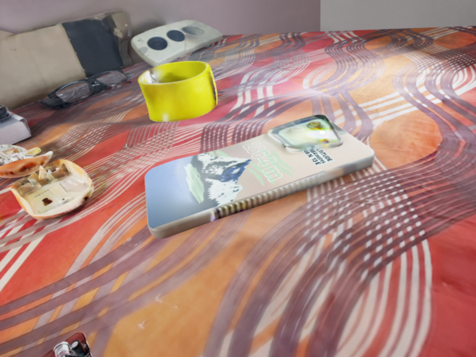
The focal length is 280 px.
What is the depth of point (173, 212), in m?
0.19
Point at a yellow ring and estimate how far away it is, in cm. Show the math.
Pixel: (177, 101)
Opposite edges: (145, 99), (215, 82)
Size in the image = √((215 − 145)² + (99 − 82)²) = 72 px
True size ≈ 8.9 cm
Distance from the camera = focal length × true size / size in the image = 280 × 8.9 / 72 = 34.6 cm
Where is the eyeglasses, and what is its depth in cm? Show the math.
Pixel: (80, 86)
Opposite edges: (54, 98), (125, 74)
Size in the image = √((125 − 54)² + (98 − 74)²) = 75 px
True size ≈ 13.6 cm
Distance from the camera = focal length × true size / size in the image = 280 × 13.6 / 75 = 50.8 cm
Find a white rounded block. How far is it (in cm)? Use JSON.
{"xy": [164, 43], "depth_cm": 63.2}
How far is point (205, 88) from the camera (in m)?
0.34
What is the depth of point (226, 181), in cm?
20.7
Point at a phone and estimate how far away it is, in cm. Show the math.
Pixel: (267, 180)
Opposite edges: (146, 207), (353, 136)
Size in the image = √((353 − 146)² + (207 − 136)²) = 219 px
True size ≈ 17.0 cm
Distance from the camera = focal length × true size / size in the image = 280 × 17.0 / 219 = 21.7 cm
